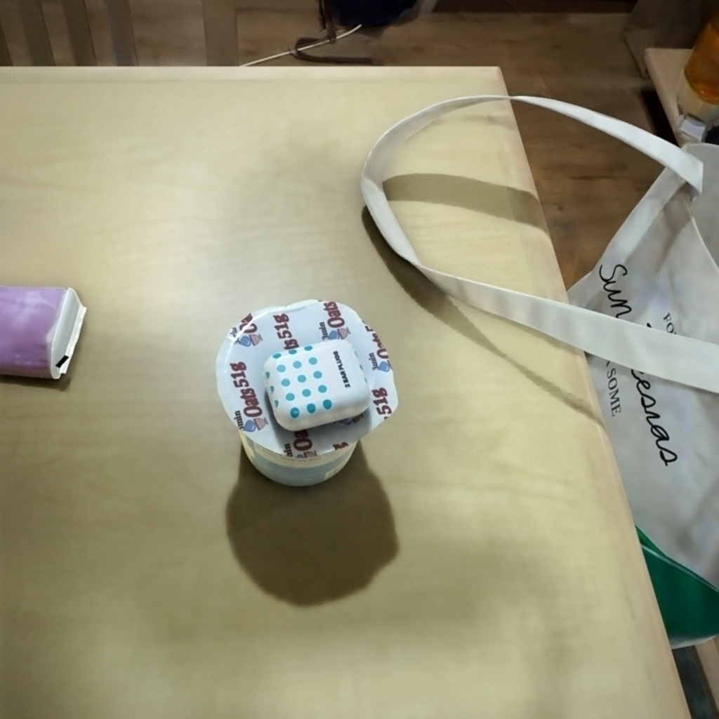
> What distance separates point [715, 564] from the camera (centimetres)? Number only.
53.2
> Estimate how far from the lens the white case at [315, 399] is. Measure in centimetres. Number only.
39.4
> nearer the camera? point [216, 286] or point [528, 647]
point [528, 647]
